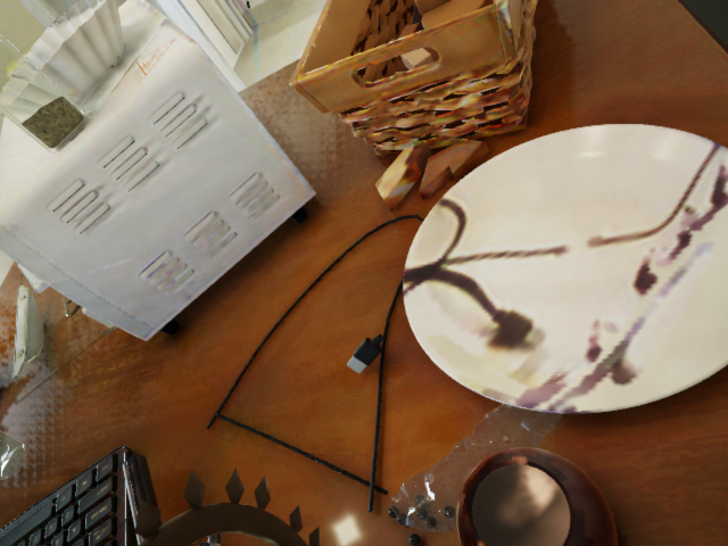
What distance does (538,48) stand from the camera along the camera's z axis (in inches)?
20.16

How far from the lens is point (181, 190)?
1.417ft

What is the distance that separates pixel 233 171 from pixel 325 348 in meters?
0.18

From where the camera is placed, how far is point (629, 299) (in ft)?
1.04

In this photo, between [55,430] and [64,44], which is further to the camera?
[55,430]

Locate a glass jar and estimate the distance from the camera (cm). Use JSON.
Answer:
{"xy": [1, 80], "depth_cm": 35.1}

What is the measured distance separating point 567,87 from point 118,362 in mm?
533

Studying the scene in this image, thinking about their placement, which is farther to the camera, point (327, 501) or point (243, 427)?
point (243, 427)

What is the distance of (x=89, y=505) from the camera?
416 mm

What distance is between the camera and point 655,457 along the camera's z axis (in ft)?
0.89

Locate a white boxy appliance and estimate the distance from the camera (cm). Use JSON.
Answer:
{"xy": [224, 187], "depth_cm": 44.9}

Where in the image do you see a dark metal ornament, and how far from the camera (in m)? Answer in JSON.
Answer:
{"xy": [200, 515], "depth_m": 0.163}

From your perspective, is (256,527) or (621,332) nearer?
(256,527)

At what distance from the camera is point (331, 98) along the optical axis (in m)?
0.45

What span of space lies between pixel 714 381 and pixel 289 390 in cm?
28.4

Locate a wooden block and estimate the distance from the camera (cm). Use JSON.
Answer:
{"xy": [403, 170], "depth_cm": 47.3}

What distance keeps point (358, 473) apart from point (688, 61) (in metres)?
0.41

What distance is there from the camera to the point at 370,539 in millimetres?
313

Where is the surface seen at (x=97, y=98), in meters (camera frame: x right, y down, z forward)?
(-0.233, -0.152, 0.428)

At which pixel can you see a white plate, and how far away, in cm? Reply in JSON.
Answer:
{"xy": [638, 314], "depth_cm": 31.1}

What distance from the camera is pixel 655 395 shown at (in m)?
0.26

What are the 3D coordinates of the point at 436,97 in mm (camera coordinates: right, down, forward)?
(60, -148, 426)
